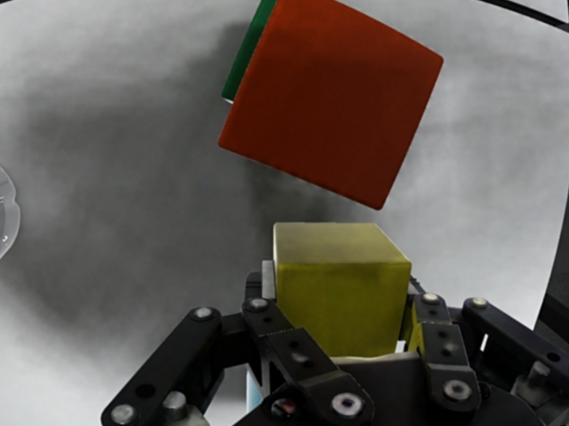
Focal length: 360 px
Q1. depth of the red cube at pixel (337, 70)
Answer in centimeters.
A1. The red cube at pixel (337, 70) lies at roughly 8.8 centimeters from the camera.

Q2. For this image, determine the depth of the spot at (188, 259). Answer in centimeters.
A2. From the viewpoint of this photo, the spot at (188, 259) is 20.3 centimeters away.

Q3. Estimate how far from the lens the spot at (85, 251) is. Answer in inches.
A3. From the lens, the spot at (85, 251) is about 7.8 inches away.

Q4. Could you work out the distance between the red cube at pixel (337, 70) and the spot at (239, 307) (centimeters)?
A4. Measured in 3D, the distance from the red cube at pixel (337, 70) to the spot at (239, 307) is 16.4 centimeters.

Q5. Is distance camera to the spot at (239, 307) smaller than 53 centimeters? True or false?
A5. true

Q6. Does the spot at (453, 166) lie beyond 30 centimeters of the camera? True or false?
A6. false

